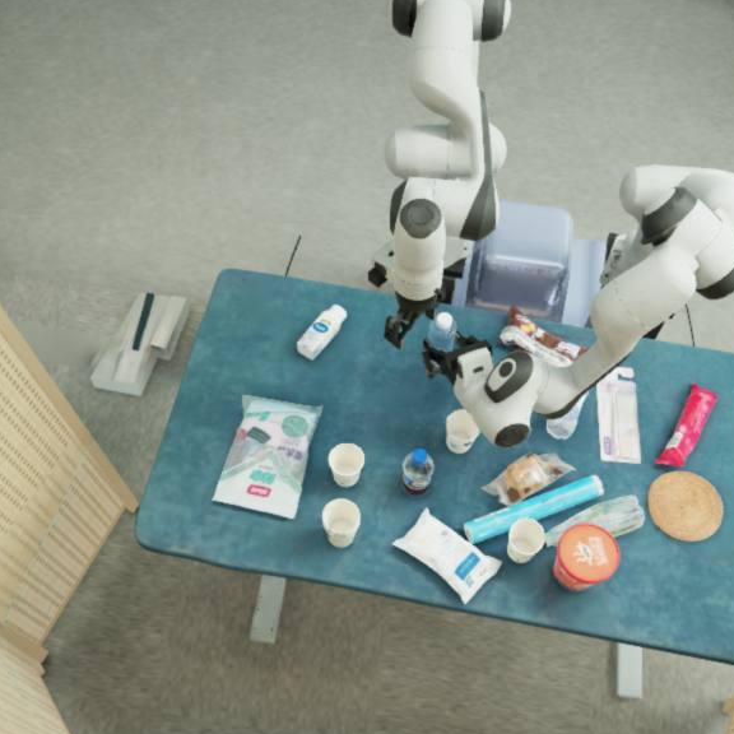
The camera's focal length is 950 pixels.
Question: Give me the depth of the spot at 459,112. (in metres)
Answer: Somewhere near 1.63 m.

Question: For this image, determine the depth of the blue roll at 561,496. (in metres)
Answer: Somewhere near 1.95 m.

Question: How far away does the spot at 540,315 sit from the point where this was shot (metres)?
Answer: It's roughly 2.41 m from the lens.

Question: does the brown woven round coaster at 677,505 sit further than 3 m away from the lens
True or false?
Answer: false

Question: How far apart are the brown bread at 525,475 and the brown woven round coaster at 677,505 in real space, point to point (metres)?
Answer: It comes to 0.33 m.

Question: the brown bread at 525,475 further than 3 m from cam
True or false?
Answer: false

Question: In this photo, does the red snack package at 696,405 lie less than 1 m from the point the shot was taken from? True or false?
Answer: false

